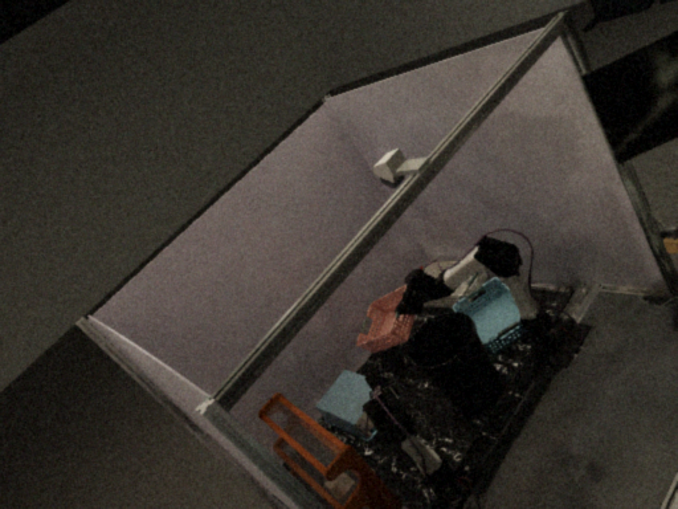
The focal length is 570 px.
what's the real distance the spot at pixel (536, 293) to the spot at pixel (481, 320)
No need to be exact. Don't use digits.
twenty-three centimetres

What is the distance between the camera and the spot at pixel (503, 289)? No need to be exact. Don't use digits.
two hundred twenty-one centimetres

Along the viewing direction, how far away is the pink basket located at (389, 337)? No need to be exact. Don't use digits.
two hundred twelve centimetres

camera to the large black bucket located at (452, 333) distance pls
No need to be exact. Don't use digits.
one hundred ninety-four centimetres

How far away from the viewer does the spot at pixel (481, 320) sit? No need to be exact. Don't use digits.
two hundred twenty-one centimetres

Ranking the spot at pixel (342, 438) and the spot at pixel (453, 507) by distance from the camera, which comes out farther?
the spot at pixel (342, 438)

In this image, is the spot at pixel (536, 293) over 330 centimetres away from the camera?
no

